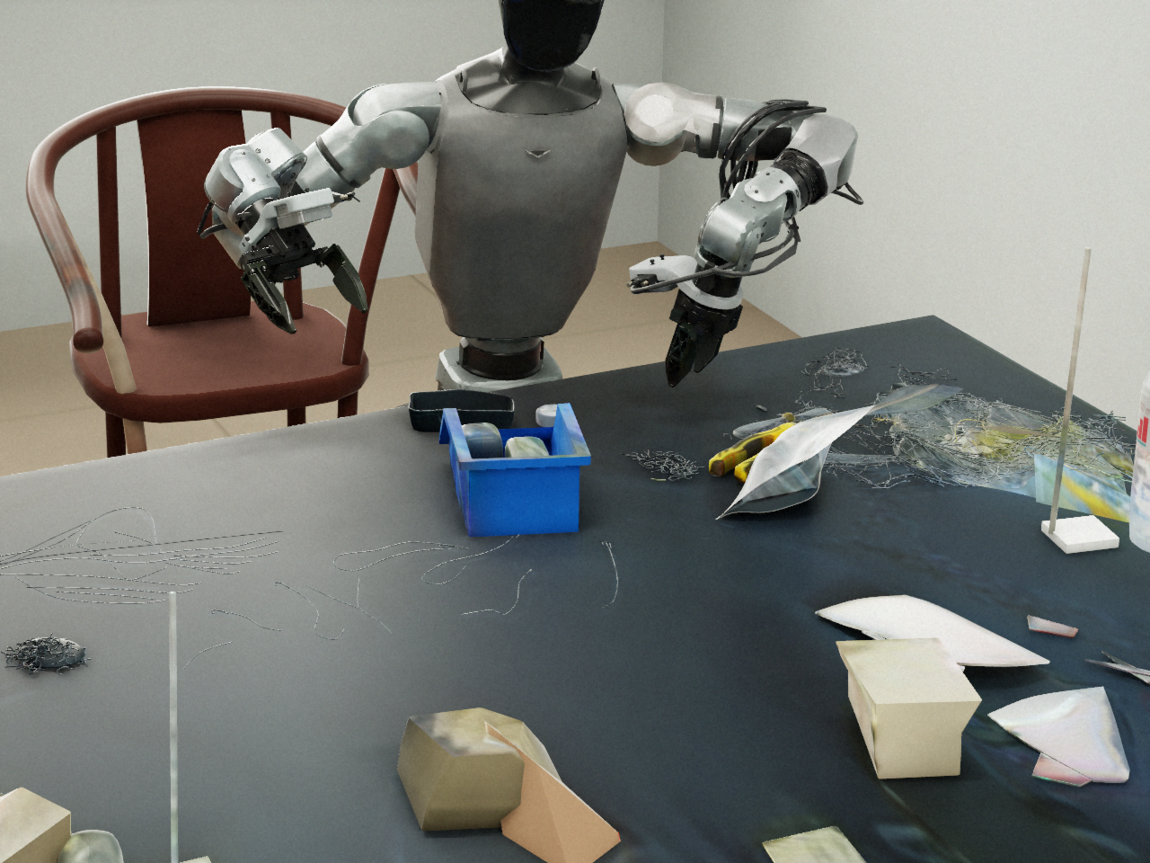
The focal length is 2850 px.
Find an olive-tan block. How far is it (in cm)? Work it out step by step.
Pixel: (457, 792)
Endpoints: (400, 778), (550, 760)
Size in the image = sqrt((550 - 400)**2 + (778 - 760)**2) = 151 px
True size ~ 12.2 cm
Depth = focal length * true size / size in the image = 2850 * 12.2 / 151 = 230.3 cm
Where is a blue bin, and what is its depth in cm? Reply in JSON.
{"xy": [529, 481], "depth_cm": 273.4}
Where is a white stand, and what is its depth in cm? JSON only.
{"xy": [1076, 536], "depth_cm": 274.9}
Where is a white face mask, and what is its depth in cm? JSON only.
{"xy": [926, 620], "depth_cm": 254.4}
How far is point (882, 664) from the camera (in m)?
2.36
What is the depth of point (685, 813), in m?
2.27
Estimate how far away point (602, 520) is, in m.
2.79
